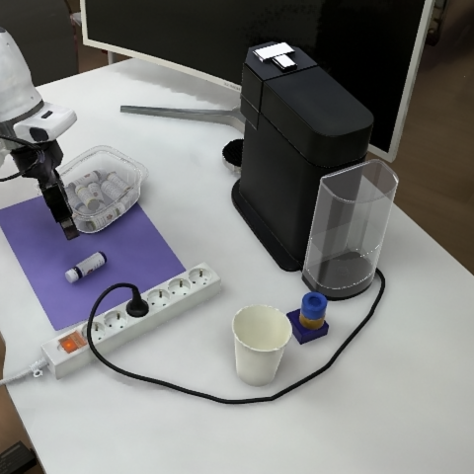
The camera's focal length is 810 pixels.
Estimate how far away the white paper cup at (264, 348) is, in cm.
128.6
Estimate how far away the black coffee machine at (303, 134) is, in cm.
137.5
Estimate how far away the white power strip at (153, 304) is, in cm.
135.0
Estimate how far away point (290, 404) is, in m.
1.227
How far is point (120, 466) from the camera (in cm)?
116.4
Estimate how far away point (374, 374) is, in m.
1.260
